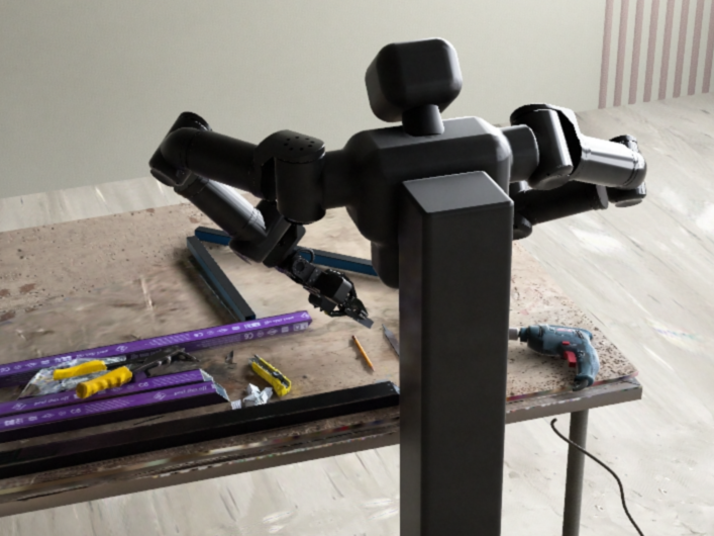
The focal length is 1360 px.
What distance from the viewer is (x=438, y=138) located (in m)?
2.35

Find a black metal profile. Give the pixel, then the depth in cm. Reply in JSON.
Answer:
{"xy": [94, 445], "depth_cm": 259.1}

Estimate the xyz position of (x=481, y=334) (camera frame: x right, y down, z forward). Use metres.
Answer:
(0.212, 0.113, 2.326)

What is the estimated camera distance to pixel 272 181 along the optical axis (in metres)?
2.38

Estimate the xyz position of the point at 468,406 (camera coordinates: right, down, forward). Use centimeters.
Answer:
(19.5, 24.2, 238.6)

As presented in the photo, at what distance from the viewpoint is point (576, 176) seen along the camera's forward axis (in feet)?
8.20

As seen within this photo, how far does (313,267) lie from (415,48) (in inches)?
21.92

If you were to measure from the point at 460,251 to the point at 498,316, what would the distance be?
0.15 meters

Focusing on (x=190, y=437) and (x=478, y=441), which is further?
(x=190, y=437)

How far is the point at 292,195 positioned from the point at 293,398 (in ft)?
1.81

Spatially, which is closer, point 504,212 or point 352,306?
point 504,212

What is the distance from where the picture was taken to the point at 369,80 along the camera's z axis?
7.943 feet

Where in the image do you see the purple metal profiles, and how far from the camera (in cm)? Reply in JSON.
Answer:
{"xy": [108, 415], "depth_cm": 269.5}

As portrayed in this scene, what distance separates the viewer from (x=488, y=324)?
2321 millimetres

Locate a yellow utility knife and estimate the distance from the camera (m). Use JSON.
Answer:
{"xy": [279, 386], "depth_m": 2.791}

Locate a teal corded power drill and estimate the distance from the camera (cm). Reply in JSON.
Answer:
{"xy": [571, 349], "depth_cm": 286.1}

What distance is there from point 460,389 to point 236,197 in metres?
0.60

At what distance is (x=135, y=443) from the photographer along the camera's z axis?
260.0 centimetres

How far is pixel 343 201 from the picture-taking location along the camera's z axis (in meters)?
2.35

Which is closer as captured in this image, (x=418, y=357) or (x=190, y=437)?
(x=418, y=357)

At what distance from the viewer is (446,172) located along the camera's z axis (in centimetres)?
232.8
